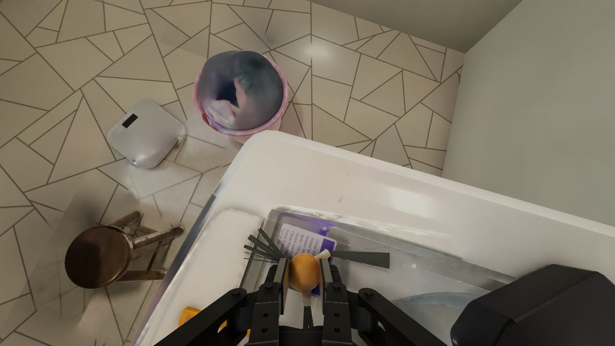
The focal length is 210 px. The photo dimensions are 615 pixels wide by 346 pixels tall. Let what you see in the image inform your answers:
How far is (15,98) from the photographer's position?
111.2 centimetres

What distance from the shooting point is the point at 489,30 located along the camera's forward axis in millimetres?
1188

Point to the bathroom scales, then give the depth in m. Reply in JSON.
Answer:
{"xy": [152, 133], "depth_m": 1.095}

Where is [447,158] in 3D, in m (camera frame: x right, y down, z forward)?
(0.783, -0.082, 1.197)

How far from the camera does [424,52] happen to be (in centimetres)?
133.9

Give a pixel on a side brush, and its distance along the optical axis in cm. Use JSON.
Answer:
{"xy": [298, 279], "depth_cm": 17.0}

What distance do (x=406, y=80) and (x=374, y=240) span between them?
1.340 meters

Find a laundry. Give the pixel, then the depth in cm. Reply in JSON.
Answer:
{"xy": [236, 99], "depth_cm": 79.1}

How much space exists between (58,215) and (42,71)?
2.600 feet

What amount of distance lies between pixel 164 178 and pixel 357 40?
1360mm

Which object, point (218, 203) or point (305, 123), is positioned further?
point (305, 123)

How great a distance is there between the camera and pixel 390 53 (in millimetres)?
1321

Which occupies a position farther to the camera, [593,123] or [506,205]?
[593,123]

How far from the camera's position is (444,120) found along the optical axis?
125.8cm

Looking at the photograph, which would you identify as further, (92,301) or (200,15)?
(200,15)

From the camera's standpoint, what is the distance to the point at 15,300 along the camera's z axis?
0.946m

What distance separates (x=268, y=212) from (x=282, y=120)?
1037 millimetres

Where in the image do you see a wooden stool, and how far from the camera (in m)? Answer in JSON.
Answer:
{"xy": [104, 251], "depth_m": 0.773}

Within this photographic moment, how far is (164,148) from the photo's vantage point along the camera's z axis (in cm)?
108.5

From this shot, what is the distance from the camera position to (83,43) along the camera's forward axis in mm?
1196

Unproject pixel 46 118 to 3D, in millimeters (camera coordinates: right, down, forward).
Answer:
(-1351, -282, 1104)
